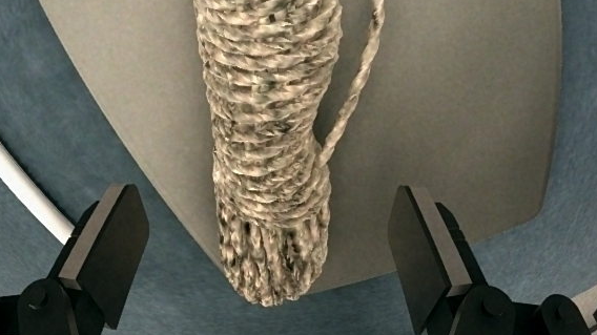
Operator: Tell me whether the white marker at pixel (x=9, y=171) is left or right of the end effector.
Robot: Easy: left.
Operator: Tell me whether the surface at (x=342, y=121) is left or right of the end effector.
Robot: Easy: right.
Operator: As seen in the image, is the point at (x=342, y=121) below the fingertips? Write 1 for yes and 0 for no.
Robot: 0.
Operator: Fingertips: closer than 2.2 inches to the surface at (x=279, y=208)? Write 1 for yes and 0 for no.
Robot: 1
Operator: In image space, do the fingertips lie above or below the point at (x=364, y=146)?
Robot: The fingertips appear below the point at (x=364, y=146) in the 2D image.
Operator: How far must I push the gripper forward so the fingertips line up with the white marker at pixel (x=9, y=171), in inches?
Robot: The white marker at pixel (x=9, y=171) is 2.0 inches ahead.
